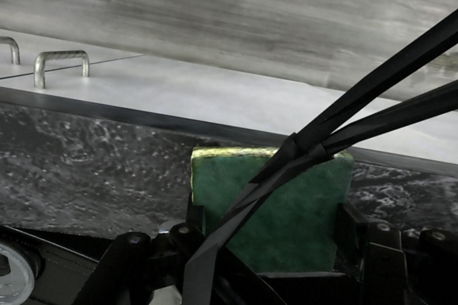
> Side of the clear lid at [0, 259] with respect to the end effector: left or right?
Left
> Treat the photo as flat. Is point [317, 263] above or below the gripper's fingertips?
Below
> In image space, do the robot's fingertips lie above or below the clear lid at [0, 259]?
Above
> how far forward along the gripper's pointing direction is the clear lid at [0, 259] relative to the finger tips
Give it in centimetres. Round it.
11 cm
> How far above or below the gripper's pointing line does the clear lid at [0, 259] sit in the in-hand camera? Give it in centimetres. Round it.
Down by 12 cm
